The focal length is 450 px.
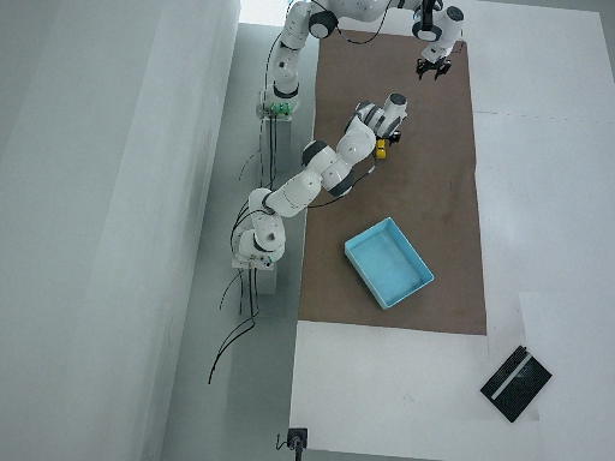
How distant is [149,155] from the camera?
5.776 ft

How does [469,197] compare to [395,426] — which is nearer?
[395,426]

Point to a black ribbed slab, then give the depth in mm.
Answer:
(527,382), 1776 mm

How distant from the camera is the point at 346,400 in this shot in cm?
173.7

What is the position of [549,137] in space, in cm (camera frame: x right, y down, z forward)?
(120.4, -46.3, 222.8)

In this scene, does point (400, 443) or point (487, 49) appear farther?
point (487, 49)

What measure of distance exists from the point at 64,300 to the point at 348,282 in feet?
3.57

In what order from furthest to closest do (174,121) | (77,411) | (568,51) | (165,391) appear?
(568,51), (165,391), (174,121), (77,411)

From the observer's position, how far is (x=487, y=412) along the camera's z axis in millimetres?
1742

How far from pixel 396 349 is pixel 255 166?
1616mm

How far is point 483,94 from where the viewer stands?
90.90 inches

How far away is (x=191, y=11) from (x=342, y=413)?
6.355ft

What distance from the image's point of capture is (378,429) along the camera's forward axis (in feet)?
5.59

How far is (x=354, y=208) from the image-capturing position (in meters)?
2.04

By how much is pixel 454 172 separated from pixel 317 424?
1.28m

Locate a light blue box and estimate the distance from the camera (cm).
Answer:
(377,258), 195.0 cm

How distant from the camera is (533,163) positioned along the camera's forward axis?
216.7cm

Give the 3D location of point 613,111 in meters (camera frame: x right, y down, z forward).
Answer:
(1.573, -0.615, 2.305)

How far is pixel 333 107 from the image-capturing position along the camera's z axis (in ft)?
7.34
